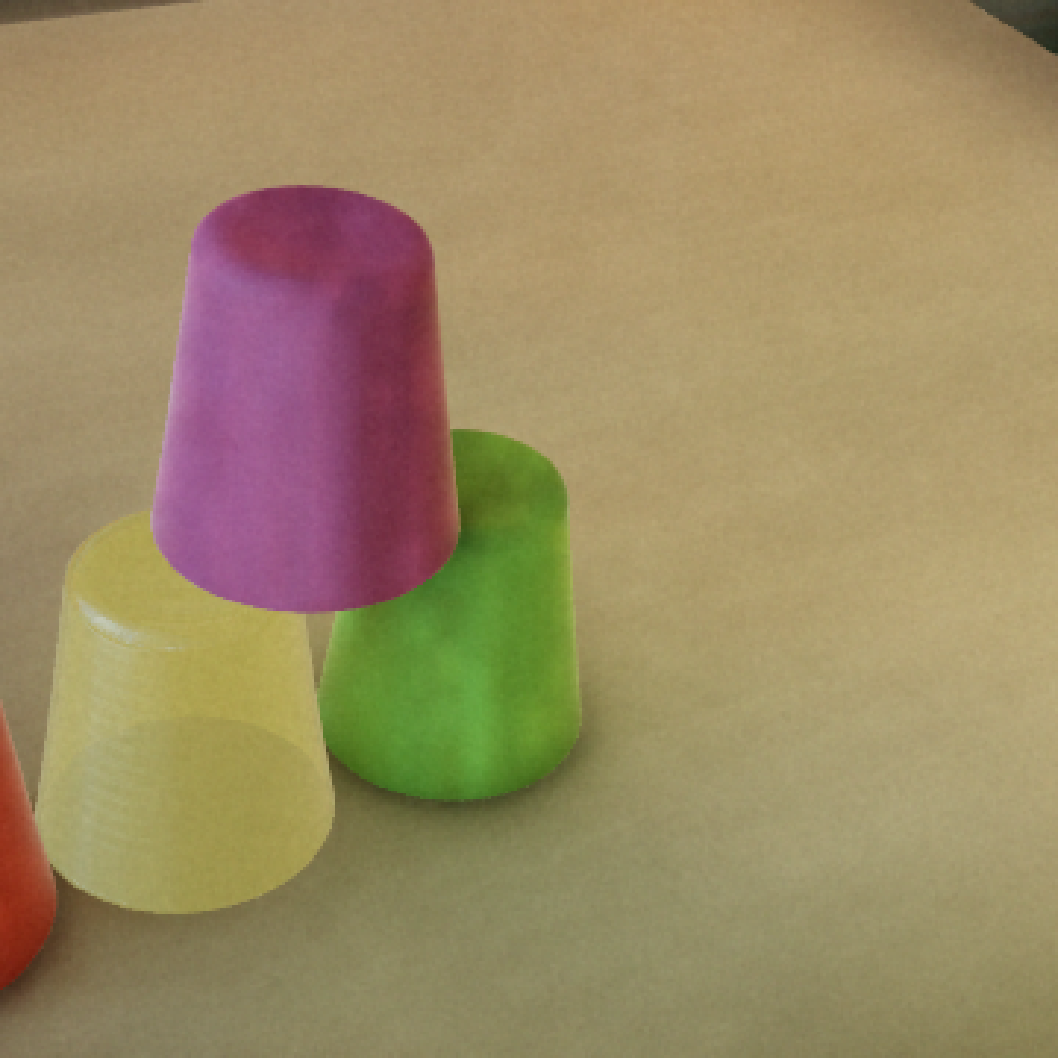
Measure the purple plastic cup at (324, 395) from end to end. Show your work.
Real size ~ 10.2 cm
Edges: (292, 611), (355, 191)
Size in pixels = sqrt((355 - 292)**2 + (611 - 191)**2) = 425 px
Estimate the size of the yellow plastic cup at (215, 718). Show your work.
Real size ~ 6.7 cm
Edges: (50, 698), (323, 731)
Size in pixels = sqrt((323 - 50)**2 + (731 - 698)**2) = 275 px
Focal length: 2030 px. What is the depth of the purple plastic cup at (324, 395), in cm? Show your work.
Depth = focal length * real size / size in pixels = 2030 * 10.2 / 425 = 48.7 cm
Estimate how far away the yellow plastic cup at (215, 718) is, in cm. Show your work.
Depth = focal length * real size / size in pixels = 2030 * 6.7 / 275 = 49.5 cm
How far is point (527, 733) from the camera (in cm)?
56.4
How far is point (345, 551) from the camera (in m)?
0.48
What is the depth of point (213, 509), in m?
0.48
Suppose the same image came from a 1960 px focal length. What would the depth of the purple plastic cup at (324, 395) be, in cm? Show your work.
Depth = focal length * real size / size in pixels = 1960 * 10.2 / 425 = 47.0 cm
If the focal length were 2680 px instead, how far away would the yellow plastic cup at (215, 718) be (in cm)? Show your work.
Depth = focal length * real size / size in pixels = 2680 * 6.7 / 275 = 65.3 cm
